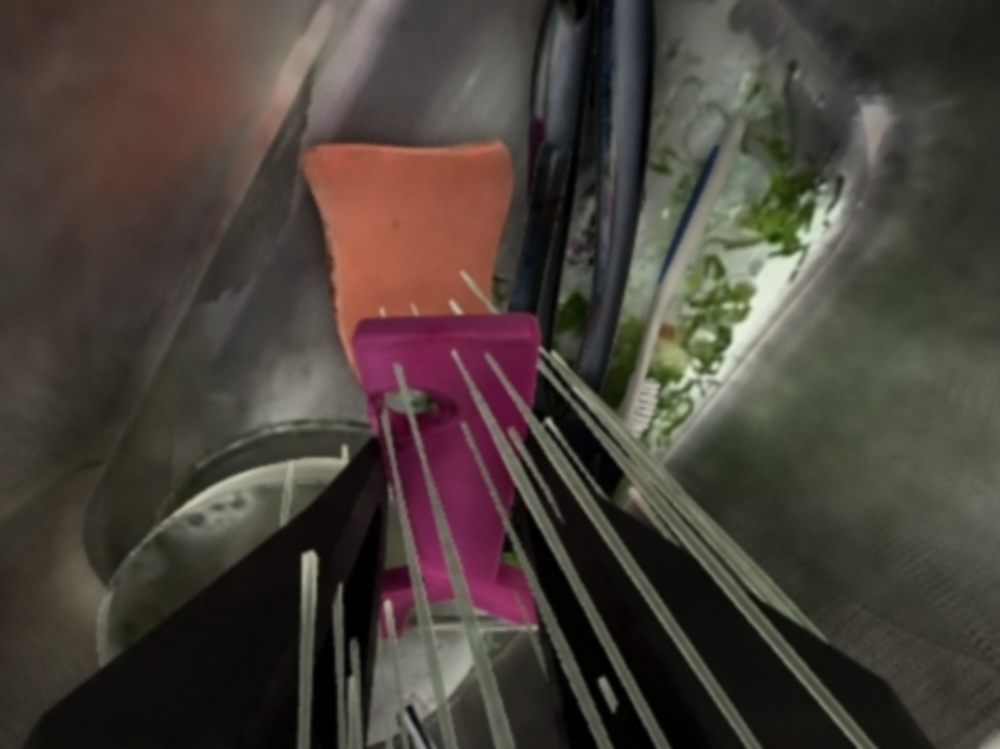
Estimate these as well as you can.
[request] How close are the fingertips to the black handled utensil seen at x=551, y=199, distance-wise?
A) 10 centimetres B) 14 centimetres C) 7 centimetres
[reply] B
